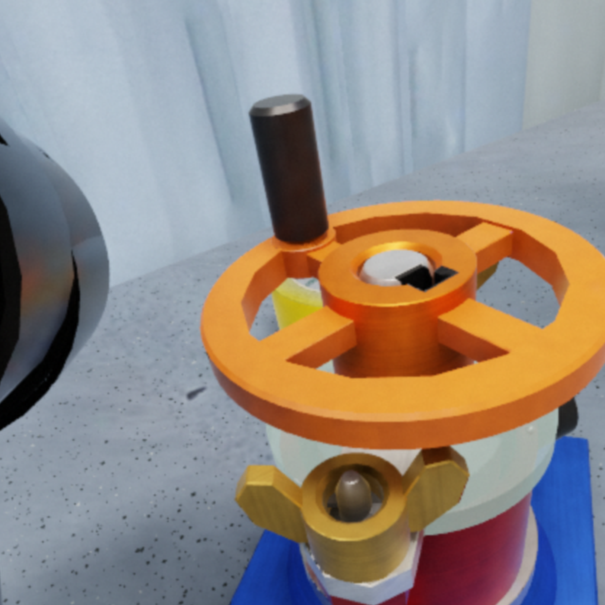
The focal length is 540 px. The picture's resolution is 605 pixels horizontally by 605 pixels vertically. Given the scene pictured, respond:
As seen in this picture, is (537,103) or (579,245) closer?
(579,245)

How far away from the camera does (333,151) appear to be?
1.913 ft

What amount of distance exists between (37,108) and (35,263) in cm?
42.3

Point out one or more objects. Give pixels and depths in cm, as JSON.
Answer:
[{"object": "wheel", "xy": [377, 341], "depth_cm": 11.8}, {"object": "nut", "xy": [293, 515], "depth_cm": 10.5}]

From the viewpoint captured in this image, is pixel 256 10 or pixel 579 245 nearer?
pixel 579 245

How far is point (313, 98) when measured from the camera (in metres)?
0.544

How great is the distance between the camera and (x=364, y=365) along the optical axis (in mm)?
124

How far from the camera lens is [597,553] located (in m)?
0.198

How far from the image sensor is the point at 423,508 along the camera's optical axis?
0.103 metres

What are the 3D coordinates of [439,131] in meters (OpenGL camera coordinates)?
(0.162, 0.189, -0.638)

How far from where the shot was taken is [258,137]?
0.460 ft

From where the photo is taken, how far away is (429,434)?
0.297 ft

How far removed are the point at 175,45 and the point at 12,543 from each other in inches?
15.10

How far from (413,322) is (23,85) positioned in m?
0.426

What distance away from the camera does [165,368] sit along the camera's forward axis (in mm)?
357

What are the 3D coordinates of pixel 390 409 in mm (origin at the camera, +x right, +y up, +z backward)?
(16, -19, -91)

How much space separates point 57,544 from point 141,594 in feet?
0.186
